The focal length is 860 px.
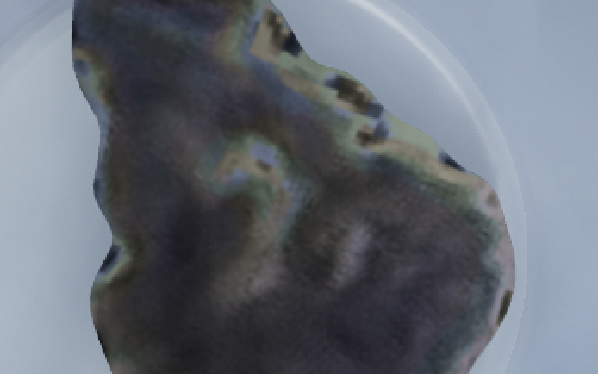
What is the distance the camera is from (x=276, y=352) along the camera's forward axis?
15.5cm

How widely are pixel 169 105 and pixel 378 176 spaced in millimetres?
39

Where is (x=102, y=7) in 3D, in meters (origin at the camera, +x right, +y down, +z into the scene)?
(-0.034, -0.030, 0.144)

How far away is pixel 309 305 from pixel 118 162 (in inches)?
1.64

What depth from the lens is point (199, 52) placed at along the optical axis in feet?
0.481

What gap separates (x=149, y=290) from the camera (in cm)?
15.0

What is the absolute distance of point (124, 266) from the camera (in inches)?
5.86

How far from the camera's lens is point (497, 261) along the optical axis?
0.158 meters

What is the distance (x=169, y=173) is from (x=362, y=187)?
0.034m

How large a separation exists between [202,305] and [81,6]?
0.184 ft

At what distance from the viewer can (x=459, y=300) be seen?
0.520 ft

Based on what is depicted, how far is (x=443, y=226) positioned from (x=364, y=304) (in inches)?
0.77

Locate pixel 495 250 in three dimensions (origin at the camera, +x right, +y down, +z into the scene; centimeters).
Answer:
(3.5, 1.1, 15.7)

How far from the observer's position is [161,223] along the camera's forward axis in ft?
0.493

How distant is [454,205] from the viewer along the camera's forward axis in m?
0.156

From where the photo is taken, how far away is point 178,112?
0.148 m

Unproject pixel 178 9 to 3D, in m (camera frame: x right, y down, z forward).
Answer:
(-0.021, -0.030, 0.146)

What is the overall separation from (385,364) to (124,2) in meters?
0.078
